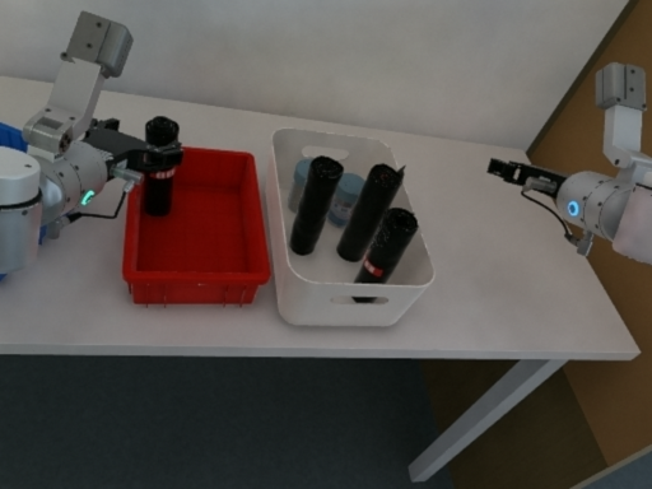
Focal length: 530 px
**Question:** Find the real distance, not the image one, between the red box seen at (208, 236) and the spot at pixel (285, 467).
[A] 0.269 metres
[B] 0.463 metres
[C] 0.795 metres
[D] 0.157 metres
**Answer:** [C] 0.795 metres

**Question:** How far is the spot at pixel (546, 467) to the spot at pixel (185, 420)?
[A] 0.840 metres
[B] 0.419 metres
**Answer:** [A] 0.840 metres

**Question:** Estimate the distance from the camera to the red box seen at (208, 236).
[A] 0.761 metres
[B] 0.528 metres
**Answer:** [A] 0.761 metres

